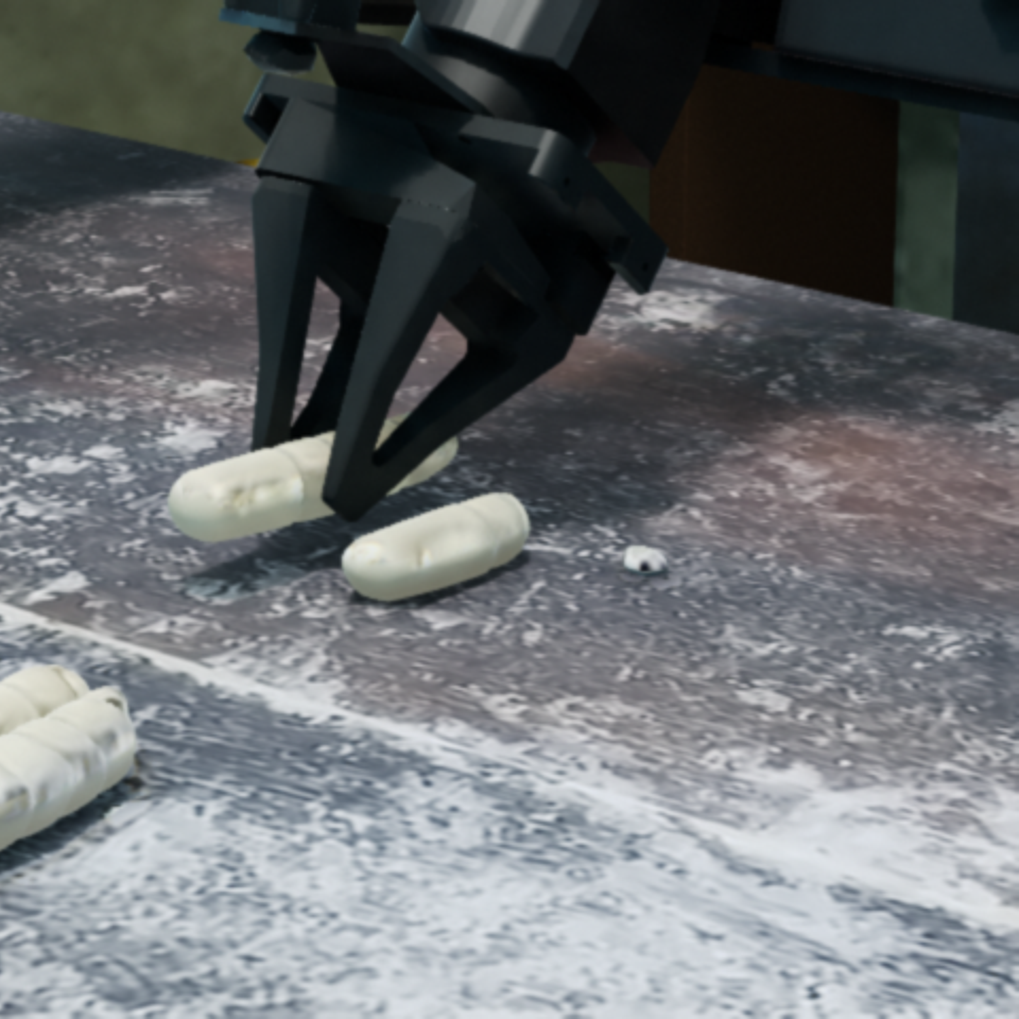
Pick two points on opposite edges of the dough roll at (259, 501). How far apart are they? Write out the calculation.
Physical size ≈ 2.0 cm
Endpoints: (247, 454), (267, 530)
Apparent size = √((267 - 247)² + (530 - 454)²) = 79 px
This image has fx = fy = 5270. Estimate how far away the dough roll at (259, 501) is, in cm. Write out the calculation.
Distance from the camera = focal length · physical size / apparent size = 5270 · 2.0 / 79 = 133.4 cm
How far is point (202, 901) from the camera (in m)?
1.143
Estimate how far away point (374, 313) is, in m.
1.337
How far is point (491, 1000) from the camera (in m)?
1.092
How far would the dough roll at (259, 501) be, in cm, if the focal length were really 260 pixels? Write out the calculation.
Distance from the camera = focal length · physical size / apparent size = 260 · 2.0 / 79 = 6.6 cm
